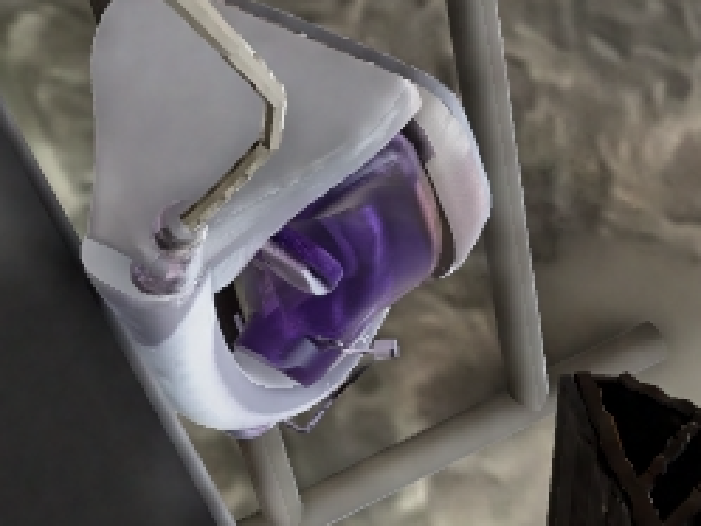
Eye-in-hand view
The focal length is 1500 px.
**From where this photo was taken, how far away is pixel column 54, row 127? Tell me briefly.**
That's 72.8 cm.

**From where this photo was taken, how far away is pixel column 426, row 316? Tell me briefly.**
That's 74.4 cm.

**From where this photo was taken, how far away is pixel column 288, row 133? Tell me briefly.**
That's 44.1 cm.

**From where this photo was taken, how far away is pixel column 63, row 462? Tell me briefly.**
That's 43.9 cm.

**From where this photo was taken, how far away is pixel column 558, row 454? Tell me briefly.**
That's 10.8 cm.

